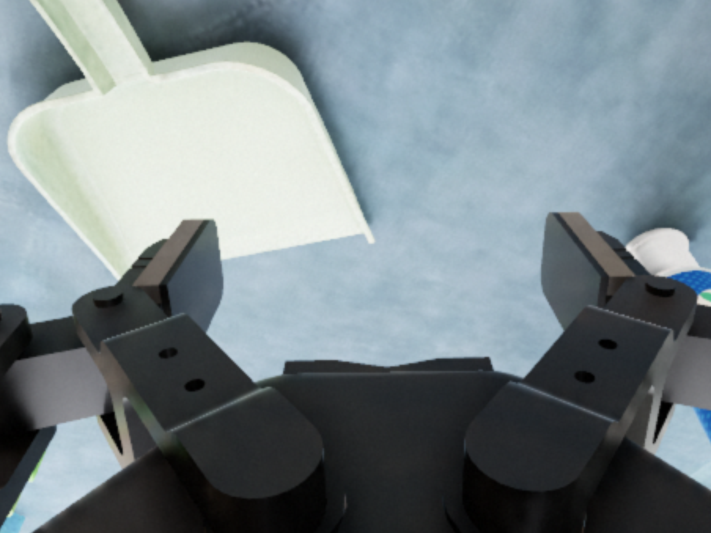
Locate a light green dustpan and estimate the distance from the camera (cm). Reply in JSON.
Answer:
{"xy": [250, 162], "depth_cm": 25.7}

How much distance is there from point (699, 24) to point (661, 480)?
0.205m

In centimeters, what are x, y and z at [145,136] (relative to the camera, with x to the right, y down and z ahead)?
(-8.5, -5.4, 24.8)

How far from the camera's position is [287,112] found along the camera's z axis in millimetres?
240

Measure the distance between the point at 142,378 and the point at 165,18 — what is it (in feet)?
0.571

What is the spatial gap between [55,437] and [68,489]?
76 millimetres

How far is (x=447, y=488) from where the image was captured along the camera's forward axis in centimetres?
6.8

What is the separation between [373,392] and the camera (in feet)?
0.278

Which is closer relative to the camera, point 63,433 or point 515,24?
point 515,24

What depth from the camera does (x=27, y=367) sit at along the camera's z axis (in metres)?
0.103

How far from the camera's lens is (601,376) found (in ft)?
0.249

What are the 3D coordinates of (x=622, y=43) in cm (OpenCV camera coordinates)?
(10.0, -8.4, 21.8)

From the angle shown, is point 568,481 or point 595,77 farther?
point 595,77

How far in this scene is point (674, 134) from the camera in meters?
0.247

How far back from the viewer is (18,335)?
0.334ft

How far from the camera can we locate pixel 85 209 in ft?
0.876

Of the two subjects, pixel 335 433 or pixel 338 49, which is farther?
pixel 338 49

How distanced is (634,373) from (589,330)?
0.010 meters
